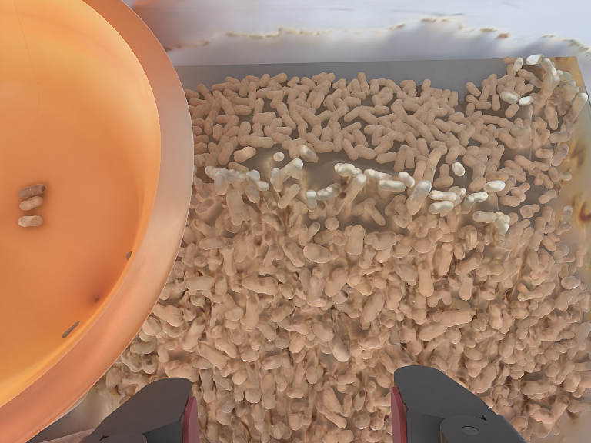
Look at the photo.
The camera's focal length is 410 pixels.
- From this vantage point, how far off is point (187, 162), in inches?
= 13.8
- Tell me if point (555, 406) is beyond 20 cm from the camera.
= Yes.
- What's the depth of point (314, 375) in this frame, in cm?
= 46.2
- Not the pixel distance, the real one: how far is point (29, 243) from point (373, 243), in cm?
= 41.2
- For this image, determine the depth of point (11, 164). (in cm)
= 51.8
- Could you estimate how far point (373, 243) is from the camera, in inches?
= 16.5
